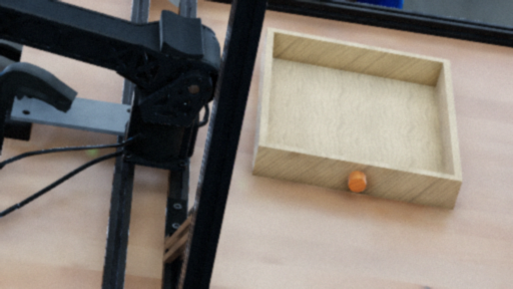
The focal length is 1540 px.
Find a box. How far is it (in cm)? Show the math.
Pixel: (373, 121)
Endpoints: (257, 100), (457, 135)
Size in pixels = √((457 - 257)² + (135 - 100)²) = 203 px
Actual size ≈ 22.0 cm
Distance from the camera = focal length · actual size / size in pixels = 1540 · 22.0 / 203 = 166.9 cm
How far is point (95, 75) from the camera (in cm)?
170.0
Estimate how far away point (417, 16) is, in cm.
190.2
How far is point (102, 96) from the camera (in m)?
1.670
